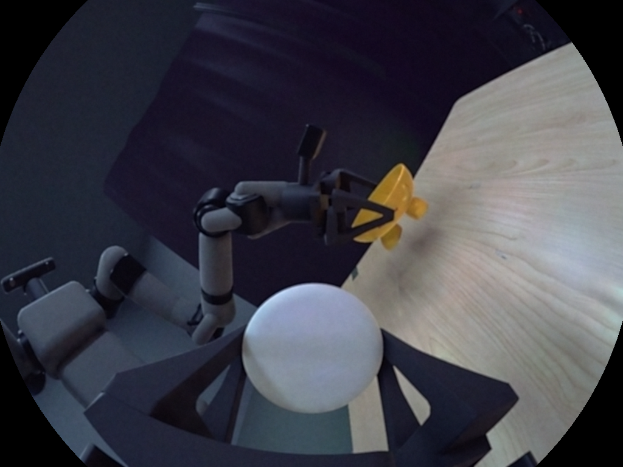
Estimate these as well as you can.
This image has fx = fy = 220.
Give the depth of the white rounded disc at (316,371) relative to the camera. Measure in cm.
8.3
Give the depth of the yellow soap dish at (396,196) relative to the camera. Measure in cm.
25.0
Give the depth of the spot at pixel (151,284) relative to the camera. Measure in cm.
39.2
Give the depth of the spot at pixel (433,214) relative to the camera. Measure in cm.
31.3
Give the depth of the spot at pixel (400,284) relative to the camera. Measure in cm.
30.0
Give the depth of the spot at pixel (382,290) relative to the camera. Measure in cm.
33.5
